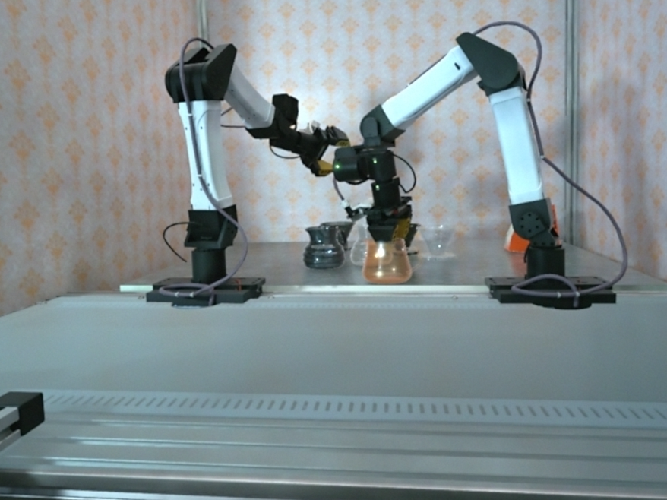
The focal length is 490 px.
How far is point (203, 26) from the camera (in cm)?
164.0
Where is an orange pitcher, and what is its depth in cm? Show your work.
Position in the image: (391, 259)
Endpoints: (364, 261), (422, 261)
Span in the image = 422 − 364 = 58 px
Actual span ≈ 11.7 cm
Depth = focal length × actual span ÷ span in the image = 490 × 11.7 ÷ 58 = 98.8 cm
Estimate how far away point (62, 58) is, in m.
0.980
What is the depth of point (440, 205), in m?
1.641
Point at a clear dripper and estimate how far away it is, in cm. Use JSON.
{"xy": [432, 241], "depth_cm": 121.6}
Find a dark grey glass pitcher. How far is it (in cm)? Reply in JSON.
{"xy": [324, 242], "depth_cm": 114.6}
